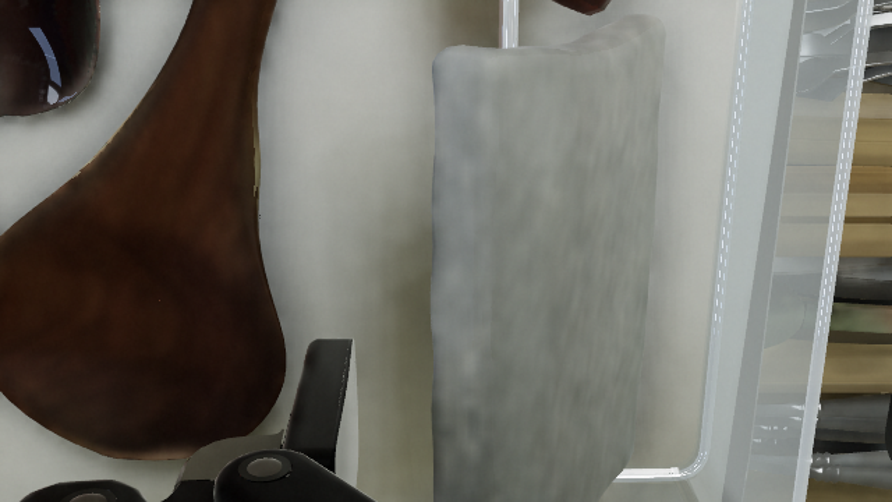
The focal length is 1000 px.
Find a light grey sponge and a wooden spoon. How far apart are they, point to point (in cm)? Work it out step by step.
Light grey sponge: pixel (524, 389), depth ≈ 16.8 cm
Wooden spoon: pixel (116, 283), depth ≈ 22.2 cm
Difference across the image ≈ 8.8 cm
Depth difference = 22.2 - 16.8 = 5.4 cm
Straight-line distance = √(difference across the image² + depth difference²) = √(8.8² + 5.4²) = 10.3 cm
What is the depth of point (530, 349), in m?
0.167
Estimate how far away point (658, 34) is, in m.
0.197
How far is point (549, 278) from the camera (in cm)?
16.7
